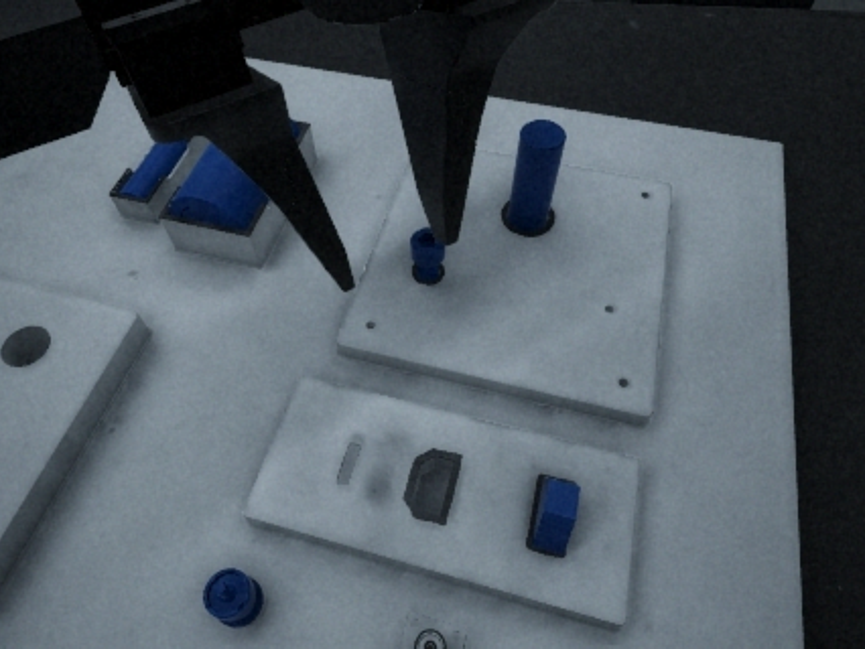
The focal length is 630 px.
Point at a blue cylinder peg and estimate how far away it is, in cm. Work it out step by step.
Pixel: (545, 165)
Opposite edges: (524, 230), (546, 119)
Span in pixels = √((546 − 524)² + (230 − 119)²) = 113 px
Real span ≈ 4.4 cm
Depth = focal length × real span / span in pixels = 630 × 4.4 / 113 = 24.5 cm
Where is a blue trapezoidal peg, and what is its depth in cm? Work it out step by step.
Pixel: (553, 526)
Opposite edges: (550, 551), (562, 480)
Span in pixels = √((562 − 550)² + (551 − 480)²) = 72 px
Real span ≈ 2.2 cm
Depth = focal length × real span / span in pixels = 630 × 2.2 / 72 = 19.2 cm
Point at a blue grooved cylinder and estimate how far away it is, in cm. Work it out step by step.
Pixel: (234, 603)
Opposite edges: (209, 581), (258, 614)
Span in pixels = √((258 − 209)² + (614 − 581)²) = 59 px
Real span ≈ 1.8 cm
Depth = focal length × real span / span in pixels = 630 × 1.8 / 59 = 19.2 cm
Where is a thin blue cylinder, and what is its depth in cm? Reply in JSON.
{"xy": [161, 157], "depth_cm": 27.3}
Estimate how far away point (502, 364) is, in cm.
22.1
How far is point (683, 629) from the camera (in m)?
0.183
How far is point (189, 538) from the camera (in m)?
0.200
